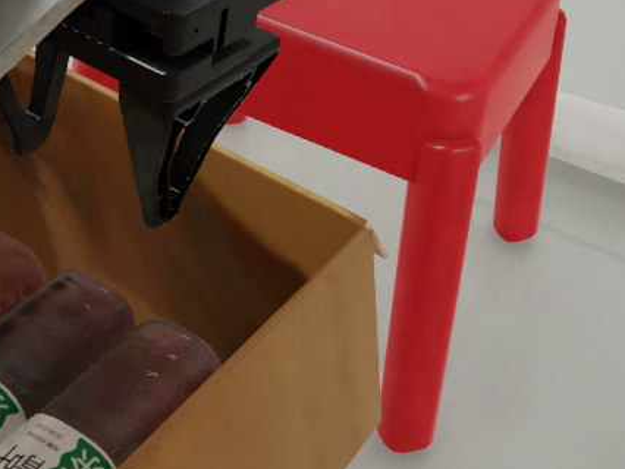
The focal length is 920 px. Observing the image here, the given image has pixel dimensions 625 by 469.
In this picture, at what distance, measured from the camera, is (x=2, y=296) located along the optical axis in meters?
0.513

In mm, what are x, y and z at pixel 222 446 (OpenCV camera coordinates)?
(-31, 74, 321)

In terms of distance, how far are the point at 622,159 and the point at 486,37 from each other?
39.0 cm

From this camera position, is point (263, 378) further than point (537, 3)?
No

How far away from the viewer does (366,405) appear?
1.480ft

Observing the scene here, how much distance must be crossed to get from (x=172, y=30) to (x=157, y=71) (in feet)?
0.044

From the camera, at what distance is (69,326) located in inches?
19.38

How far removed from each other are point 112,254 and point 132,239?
0.078 ft

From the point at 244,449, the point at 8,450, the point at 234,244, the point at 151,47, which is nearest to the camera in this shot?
the point at 151,47

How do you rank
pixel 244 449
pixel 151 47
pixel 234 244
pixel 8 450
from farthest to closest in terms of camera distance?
pixel 234 244, pixel 8 450, pixel 244 449, pixel 151 47

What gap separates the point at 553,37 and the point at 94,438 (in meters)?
0.494

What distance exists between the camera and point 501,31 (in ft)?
2.052

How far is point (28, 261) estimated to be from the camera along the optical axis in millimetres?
529

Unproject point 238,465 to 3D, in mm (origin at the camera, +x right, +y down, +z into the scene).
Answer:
(-27, 84, 335)

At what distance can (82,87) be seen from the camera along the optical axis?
462 millimetres

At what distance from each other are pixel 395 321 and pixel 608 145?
0.432m

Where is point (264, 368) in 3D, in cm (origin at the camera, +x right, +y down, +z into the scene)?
(-1.8, 5.0, 34.2)

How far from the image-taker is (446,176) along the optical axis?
1.882ft

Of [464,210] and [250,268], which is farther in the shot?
[464,210]

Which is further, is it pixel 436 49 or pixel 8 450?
pixel 436 49

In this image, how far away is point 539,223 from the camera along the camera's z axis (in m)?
0.895

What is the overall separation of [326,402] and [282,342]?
0.063m

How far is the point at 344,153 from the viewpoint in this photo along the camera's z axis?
0.601 m
